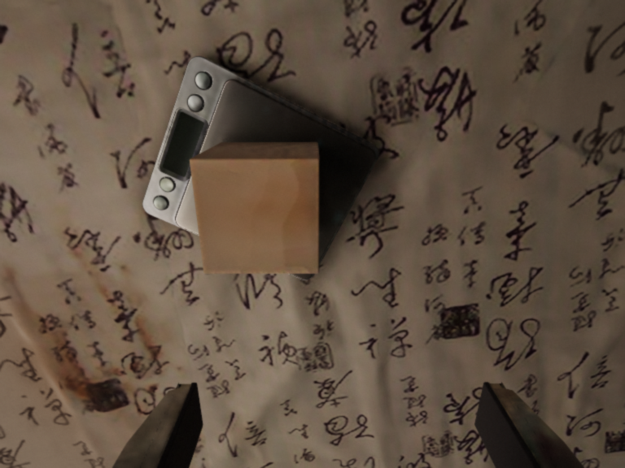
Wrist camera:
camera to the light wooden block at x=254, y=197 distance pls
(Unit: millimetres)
Approx. 171 millimetres.

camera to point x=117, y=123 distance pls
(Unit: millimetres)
Approx. 230 millimetres.

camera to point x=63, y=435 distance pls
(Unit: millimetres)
Approx. 332 millimetres.

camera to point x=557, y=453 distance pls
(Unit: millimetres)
Approx. 98 millimetres.

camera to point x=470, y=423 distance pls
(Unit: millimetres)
Approx. 332 millimetres.

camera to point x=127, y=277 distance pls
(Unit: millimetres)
Approx. 274 millimetres.

